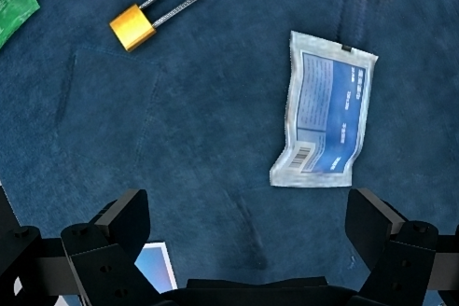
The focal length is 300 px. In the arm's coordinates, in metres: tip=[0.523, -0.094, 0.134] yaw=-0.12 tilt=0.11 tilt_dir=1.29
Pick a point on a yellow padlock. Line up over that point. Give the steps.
Yellow padlock: pixel (137, 30)
Going straight down, the gripper lands at: (240, 160)
Error right in the image ≈ -0.093 m
Error up in the image ≈ 0.119 m
Image right, in the arm's axes = (cos(yaw), sin(yaw)) = (cos(-0.12), sin(-0.12)) = (0.993, -0.120)
Image up, in the arm's axes = (-sin(yaw), cos(yaw)) = (0.120, 0.993)
Move = error right × image right + error up × image up = -0.093 × (0.993, -0.120) + 0.119 × (0.120, 0.993) = (-0.078, 0.129) m
Goal = tip + move = (0.523, -0.094) + (-0.078, 0.129) = (0.445, 0.035) m
Length of the move = √((-0.078)² + 0.129²) = 0.151 m
Lined up to begin with (within 0.02 m)? 0.151 ≥ 0.02, so no
